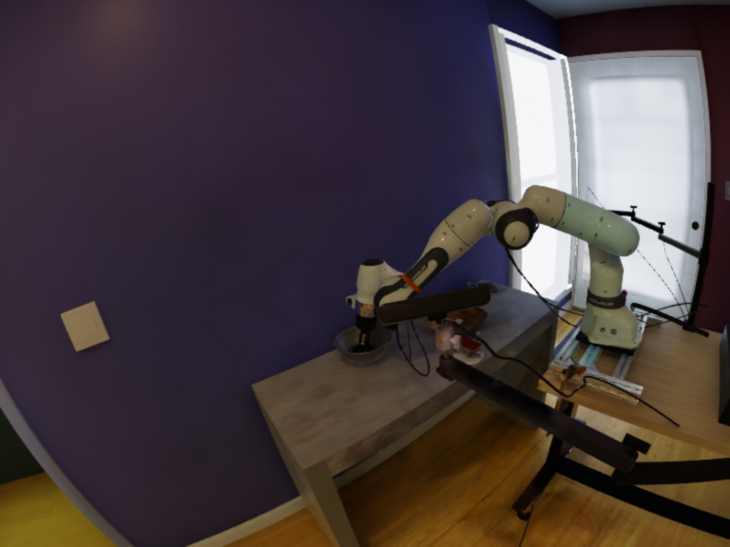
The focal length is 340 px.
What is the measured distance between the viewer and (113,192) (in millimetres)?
733

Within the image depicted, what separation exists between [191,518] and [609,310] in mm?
1725

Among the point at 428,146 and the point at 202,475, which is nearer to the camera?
the point at 202,475

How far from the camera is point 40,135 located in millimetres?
562

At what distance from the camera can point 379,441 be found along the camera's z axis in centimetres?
85.7

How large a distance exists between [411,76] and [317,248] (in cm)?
78.6

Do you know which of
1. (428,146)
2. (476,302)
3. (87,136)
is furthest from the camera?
(428,146)

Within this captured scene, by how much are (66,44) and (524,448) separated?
2415 millimetres

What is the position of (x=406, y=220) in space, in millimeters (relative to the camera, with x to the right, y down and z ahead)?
(164, -209, 1340)

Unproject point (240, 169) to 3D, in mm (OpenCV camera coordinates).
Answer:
(-367, -308, 934)

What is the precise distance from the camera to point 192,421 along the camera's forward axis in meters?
0.987

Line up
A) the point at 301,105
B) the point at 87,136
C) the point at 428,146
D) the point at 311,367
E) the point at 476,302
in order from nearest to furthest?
the point at 476,302 < the point at 87,136 < the point at 301,105 < the point at 311,367 < the point at 428,146

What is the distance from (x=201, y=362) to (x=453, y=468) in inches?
49.54

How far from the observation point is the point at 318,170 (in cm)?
108.1

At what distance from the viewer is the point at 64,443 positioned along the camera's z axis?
71.3 centimetres

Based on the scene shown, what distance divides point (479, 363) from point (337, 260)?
1.954ft

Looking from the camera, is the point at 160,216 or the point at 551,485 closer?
the point at 160,216

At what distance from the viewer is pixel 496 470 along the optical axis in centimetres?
137.1

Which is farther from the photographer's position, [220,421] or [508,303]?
[508,303]

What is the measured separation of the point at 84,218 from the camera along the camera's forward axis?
696mm

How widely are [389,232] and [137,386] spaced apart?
41.32 inches

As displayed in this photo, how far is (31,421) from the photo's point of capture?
64.1cm

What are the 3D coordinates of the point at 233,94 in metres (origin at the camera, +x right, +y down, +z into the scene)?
(-0.388, -0.528, 0.862)
